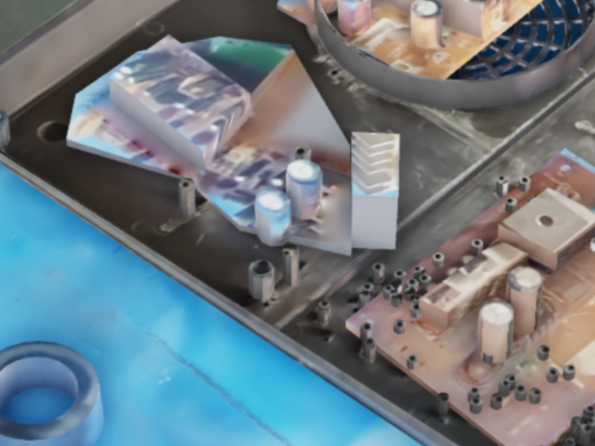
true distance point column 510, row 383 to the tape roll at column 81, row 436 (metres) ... 0.17
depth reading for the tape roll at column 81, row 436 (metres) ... 1.20
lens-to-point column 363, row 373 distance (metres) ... 1.23
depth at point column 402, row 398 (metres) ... 1.22
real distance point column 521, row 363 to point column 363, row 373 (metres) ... 0.06
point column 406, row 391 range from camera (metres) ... 1.22
